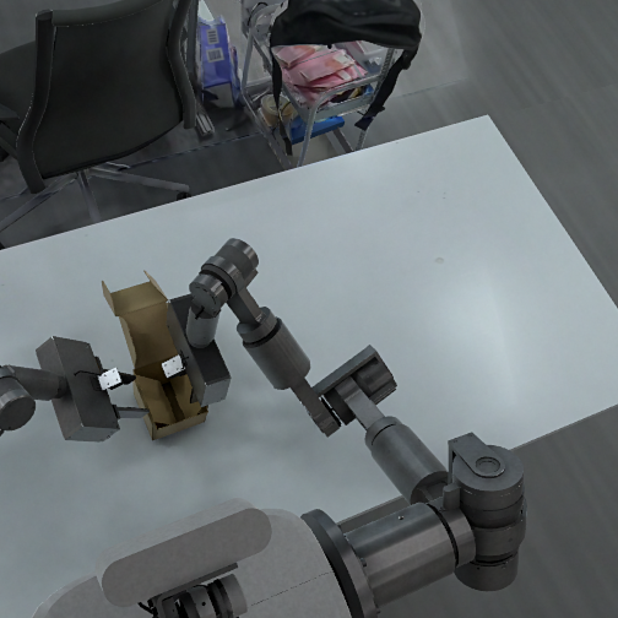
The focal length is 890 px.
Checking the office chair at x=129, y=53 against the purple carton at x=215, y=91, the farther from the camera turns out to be the purple carton.
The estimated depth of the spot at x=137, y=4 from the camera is 1.76 meters.
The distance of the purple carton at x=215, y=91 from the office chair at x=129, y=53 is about 1.01 meters.
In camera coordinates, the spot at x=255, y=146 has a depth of 2.98 meters.
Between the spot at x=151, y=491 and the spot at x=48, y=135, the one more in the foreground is the spot at x=151, y=491.
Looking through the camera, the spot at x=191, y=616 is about 0.77 meters away.
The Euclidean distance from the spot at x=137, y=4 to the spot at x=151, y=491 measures 0.95 meters.
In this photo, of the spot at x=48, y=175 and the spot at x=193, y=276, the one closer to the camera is the spot at x=193, y=276.
